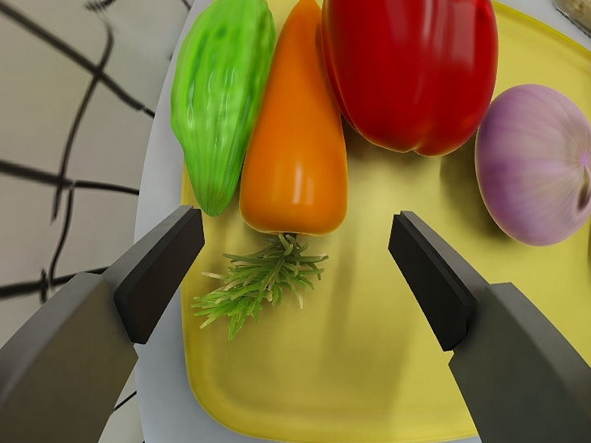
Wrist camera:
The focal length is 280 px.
Operator: Can you tell which is nearer the fingertips, the green bitter gourd or the orange carrot?
Robot: the orange carrot
Operator: On which side, left or right, of the fingers is pixel x=205, y=57?
Robot: left
Operator: State the distance between the gripper fingertips and pixel x=536, y=39.
Robot: 247 millimeters
